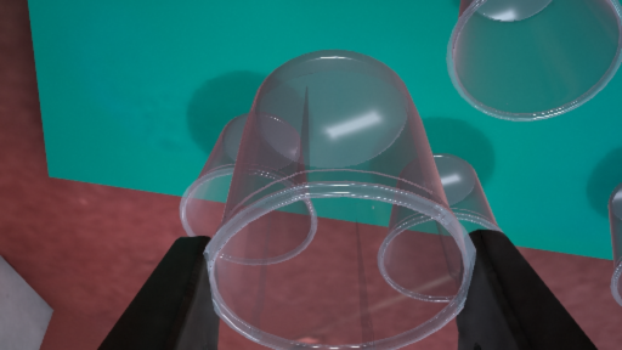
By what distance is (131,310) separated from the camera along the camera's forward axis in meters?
0.082

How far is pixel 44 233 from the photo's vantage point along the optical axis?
11.38 inches

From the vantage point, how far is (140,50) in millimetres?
219

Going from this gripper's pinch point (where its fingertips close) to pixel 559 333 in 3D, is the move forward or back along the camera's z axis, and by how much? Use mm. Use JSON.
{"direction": "back", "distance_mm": 27}

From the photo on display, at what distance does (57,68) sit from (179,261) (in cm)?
15.4

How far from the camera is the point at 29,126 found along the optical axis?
0.824 feet

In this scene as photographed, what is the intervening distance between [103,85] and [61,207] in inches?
2.78

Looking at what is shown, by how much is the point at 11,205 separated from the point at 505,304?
0.240 metres

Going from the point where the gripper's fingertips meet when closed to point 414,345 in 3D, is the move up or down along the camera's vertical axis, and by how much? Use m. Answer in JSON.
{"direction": "down", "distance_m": 0.065}

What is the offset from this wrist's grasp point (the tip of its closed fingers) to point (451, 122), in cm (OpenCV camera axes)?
(4.1, -2.9, 12.7)

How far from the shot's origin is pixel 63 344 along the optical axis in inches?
13.49

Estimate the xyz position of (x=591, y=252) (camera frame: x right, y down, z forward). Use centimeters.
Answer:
(10.4, 2.9, 26.8)

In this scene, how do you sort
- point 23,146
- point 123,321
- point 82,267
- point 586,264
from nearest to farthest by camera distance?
1. point 123,321
2. point 23,146
3. point 586,264
4. point 82,267

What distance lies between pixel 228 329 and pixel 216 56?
15.1 cm

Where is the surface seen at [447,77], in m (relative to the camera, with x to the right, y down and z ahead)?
(0.041, -0.030, 0.219)

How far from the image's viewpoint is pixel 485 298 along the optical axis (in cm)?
8.8

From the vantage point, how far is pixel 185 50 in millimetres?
218

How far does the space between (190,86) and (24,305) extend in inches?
5.57

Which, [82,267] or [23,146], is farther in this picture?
[82,267]

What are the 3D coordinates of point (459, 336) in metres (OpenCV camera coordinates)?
(0.021, 0.023, 0.104)

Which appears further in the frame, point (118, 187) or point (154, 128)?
point (118, 187)

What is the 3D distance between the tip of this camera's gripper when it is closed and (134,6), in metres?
0.133

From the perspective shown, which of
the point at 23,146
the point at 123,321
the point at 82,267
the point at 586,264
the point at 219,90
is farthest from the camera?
the point at 82,267

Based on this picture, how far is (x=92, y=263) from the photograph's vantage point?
0.300m

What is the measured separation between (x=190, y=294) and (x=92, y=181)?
185mm

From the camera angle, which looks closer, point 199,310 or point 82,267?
point 199,310

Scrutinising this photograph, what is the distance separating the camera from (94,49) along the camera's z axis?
220 mm
